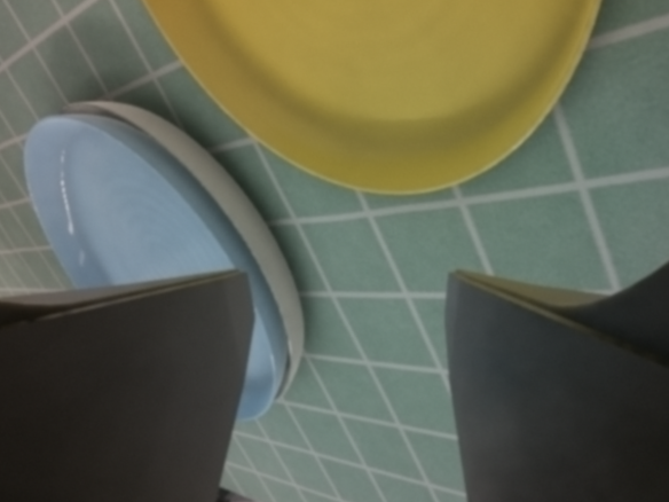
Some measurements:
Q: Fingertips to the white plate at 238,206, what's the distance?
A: 20.0 centimetres
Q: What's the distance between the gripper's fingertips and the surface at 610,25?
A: 10.4 centimetres
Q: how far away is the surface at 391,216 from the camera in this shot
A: 27.2 centimetres
